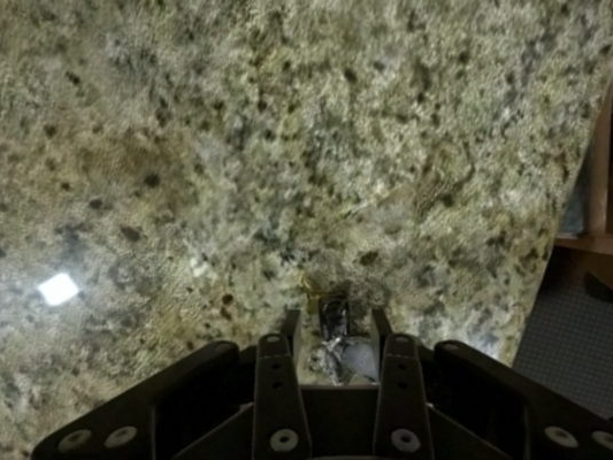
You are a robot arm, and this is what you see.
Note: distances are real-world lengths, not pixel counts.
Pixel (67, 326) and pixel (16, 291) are 3.8 centimetres apart.
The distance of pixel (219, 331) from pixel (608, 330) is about 164.0 centimetres.
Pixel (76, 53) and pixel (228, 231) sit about 13.7 centimetres from each other.
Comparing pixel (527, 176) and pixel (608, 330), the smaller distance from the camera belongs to pixel (527, 176).
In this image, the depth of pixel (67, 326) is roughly 19.6 centimetres.
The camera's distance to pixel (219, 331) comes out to 18.9 centimetres.
